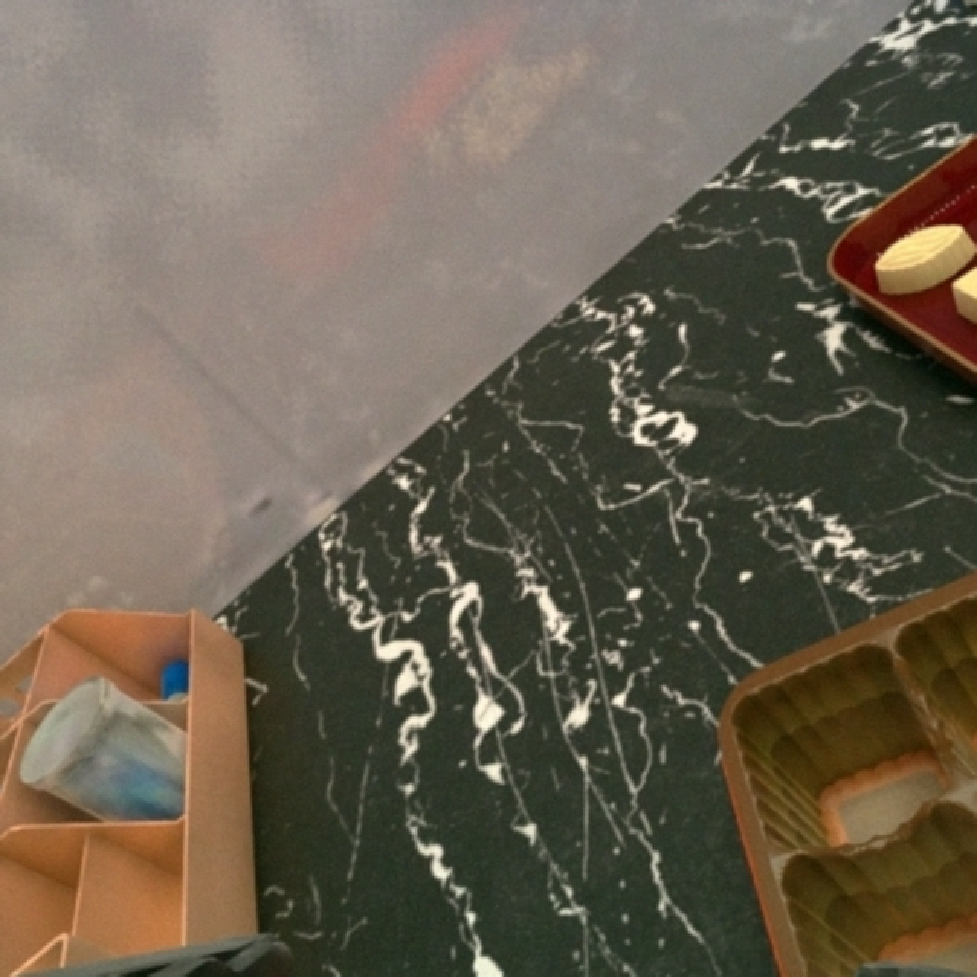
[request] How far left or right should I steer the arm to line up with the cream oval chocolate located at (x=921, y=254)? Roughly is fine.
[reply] Around 0.17 meters right.
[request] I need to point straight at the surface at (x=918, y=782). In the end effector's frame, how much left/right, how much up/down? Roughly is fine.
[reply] It's 0.11 meters right and 0.09 meters down in the gripper's frame.
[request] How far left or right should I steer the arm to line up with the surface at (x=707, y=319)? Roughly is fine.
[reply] Around 0.11 meters right.
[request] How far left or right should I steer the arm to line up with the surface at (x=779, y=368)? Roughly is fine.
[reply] Around 0.13 meters right.
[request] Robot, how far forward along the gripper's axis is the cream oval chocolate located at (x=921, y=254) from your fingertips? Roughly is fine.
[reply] 0.32 meters from the fingertips.
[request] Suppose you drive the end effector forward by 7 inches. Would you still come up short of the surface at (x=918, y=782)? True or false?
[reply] False
